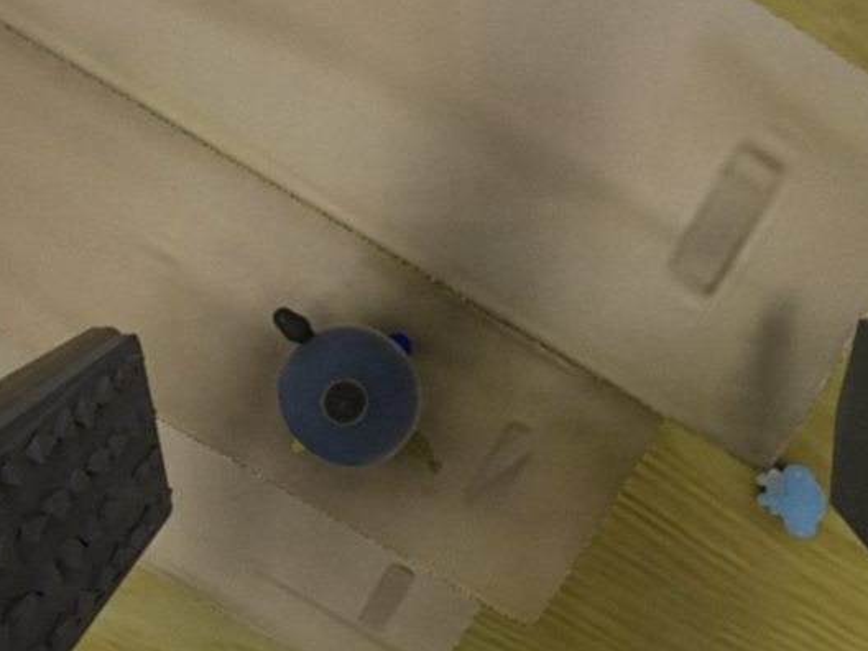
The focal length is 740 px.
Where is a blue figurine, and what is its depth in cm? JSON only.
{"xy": [336, 392], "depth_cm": 12.2}
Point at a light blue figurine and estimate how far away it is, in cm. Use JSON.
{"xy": [798, 487], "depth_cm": 26.3}
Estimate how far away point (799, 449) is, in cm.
28.7
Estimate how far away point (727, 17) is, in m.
0.112
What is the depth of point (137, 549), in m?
0.086
